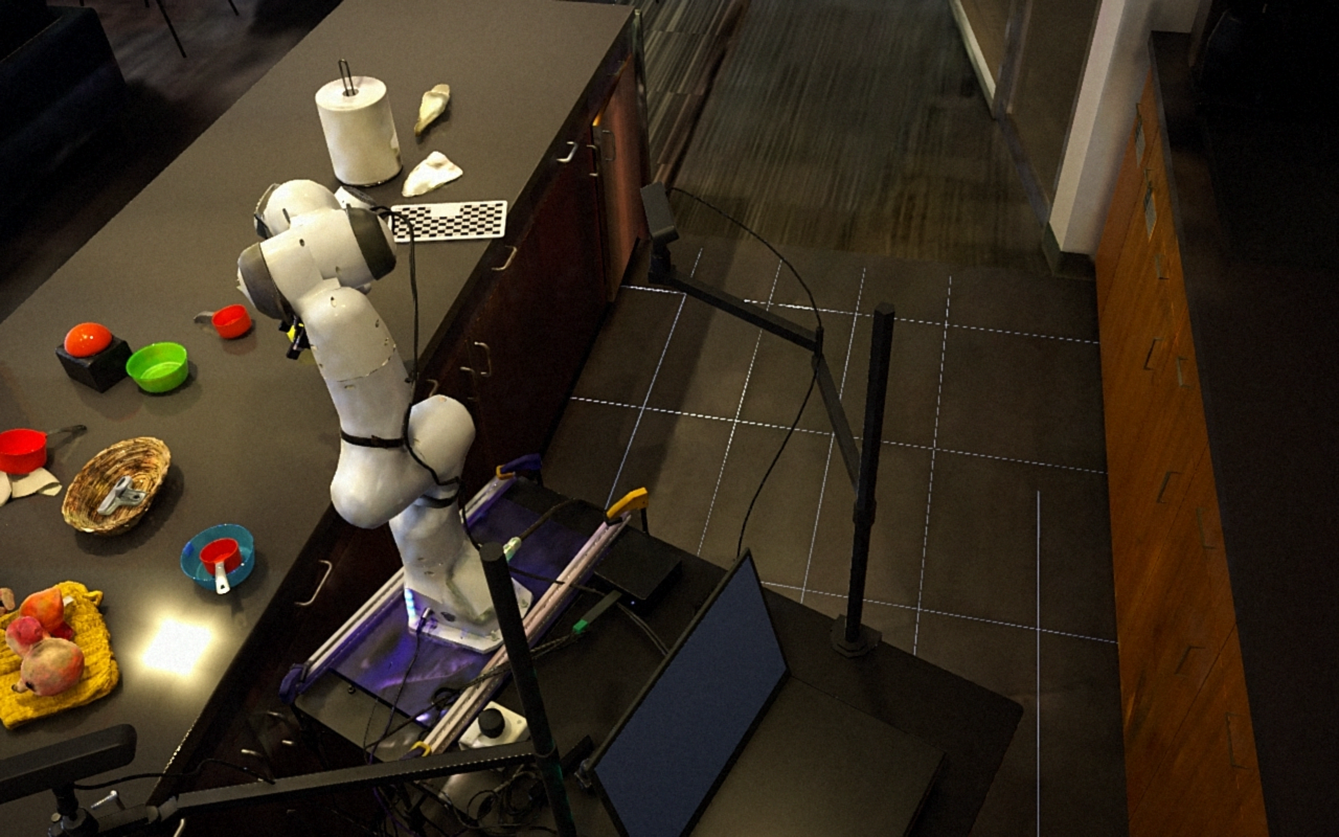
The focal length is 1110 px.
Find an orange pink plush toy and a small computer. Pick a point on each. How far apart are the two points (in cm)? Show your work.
Orange pink plush toy: at (60, 655), depth ≈ 167.6 cm
Small computer: at (654, 564), depth ≈ 191.7 cm
Offset in the image plane ≈ 90.3 cm
Depth offset = 191.7 − 167.6 = 24.1 cm
Straight-line distance = √(offset in the image plane² + depth offset²) = √(90.3² + 24.1²) = 93.5 cm
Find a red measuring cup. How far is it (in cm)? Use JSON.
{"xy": [218, 550], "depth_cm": 192.0}
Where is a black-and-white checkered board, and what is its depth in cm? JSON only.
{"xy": [493, 223], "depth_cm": 262.8}
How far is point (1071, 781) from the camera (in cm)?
254.9
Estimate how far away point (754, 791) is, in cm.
157.8
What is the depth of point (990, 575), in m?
2.98
